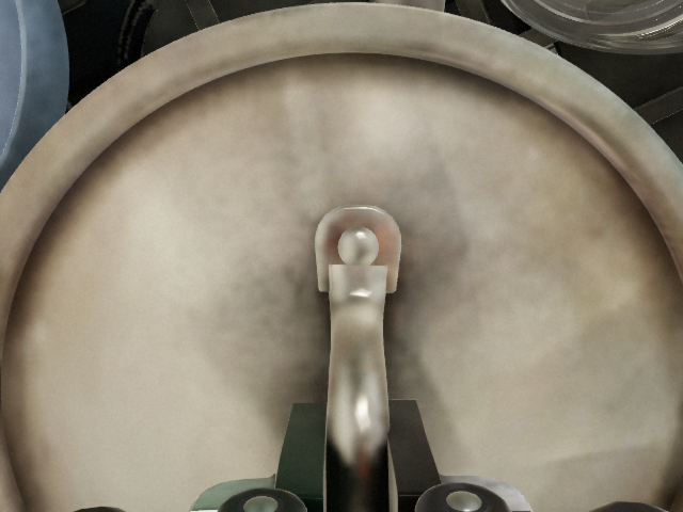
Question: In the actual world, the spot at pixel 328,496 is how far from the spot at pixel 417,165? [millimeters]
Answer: About 74 mm, straight-line.

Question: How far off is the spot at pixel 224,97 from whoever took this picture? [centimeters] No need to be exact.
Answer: It's 14 cm away.

